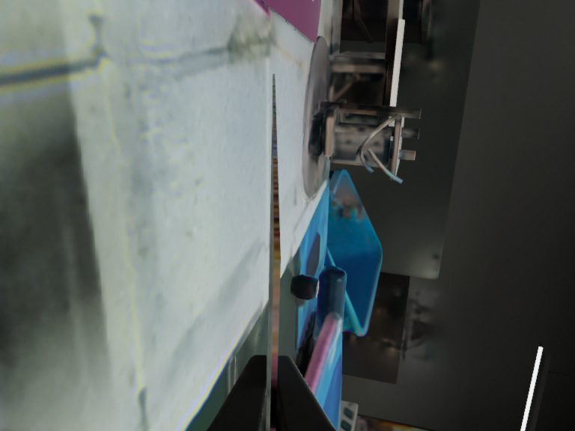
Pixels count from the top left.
In camera coordinates, pixel [155, 135] has a depth of thirty-seven centimetres.
The range from the camera to the white strip located at [394, 83] is one hundred three centimetres.
The z-distance from the camera to the light grey plate located at [274, 304] is nine centimetres.
